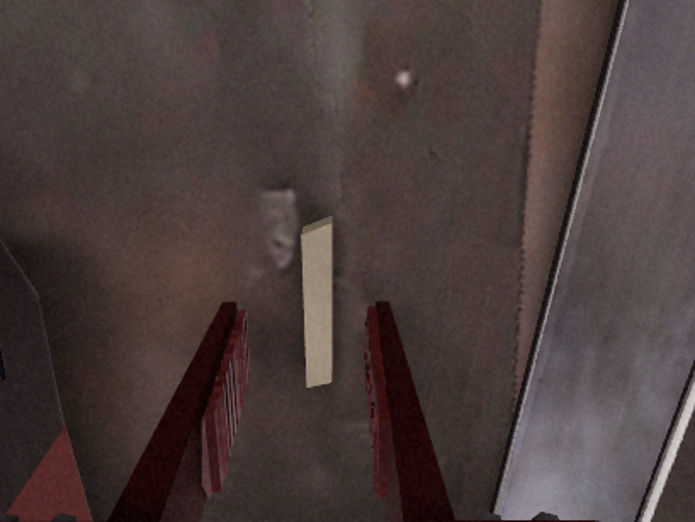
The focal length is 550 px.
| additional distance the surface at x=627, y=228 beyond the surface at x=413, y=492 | 5.2 centimeters. |
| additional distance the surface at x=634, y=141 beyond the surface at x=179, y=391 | 2.3 centimeters. |
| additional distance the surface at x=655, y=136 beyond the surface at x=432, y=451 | 3.3 centimeters. |
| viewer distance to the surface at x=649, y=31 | 12.7 centimeters. |
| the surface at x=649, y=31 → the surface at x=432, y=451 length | 10.9 centimeters. |
